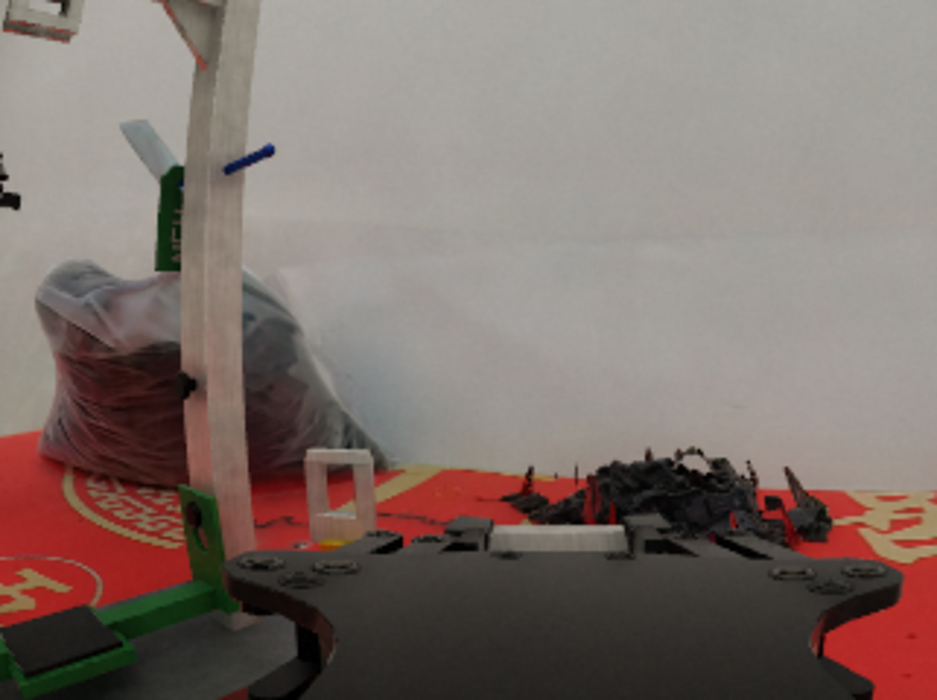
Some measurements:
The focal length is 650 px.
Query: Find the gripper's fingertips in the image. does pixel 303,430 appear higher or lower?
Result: higher
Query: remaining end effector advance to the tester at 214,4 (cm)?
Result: 11
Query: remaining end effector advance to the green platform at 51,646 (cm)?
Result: 7
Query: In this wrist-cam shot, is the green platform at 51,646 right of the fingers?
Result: no
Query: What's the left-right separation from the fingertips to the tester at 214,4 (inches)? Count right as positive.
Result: -7
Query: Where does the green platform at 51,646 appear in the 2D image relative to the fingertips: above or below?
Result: below
